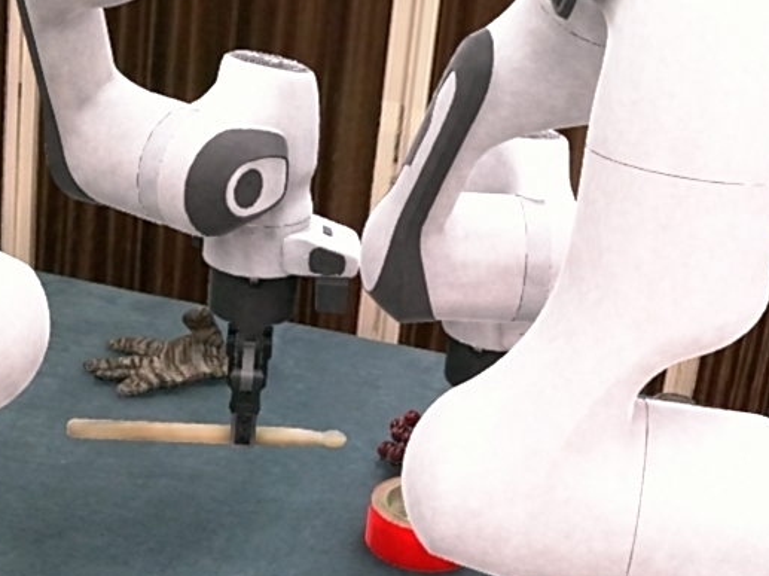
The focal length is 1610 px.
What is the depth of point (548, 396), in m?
0.84
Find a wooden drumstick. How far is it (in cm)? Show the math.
Position in the image: (79, 426)
Edge pixels: (67, 427), (230, 434)
Size in the image = √((230 - 67)² + (434 - 427)²) = 163 px
Physical size ≈ 13.9 cm
Depth = focal length · physical size / size in the image = 1610 · 13.9 / 163 = 137.3 cm
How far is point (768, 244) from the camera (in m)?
0.83
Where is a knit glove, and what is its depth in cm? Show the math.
Position in the image: (185, 363)
Edge pixels: (110, 381), (223, 337)
Size in the image = √((223 - 110)² + (381 - 337)²) = 121 px
Physical size ≈ 13.1 cm
Depth = focal length · physical size / size in the image = 1610 · 13.1 / 121 = 174.3 cm
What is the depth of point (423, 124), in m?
1.12
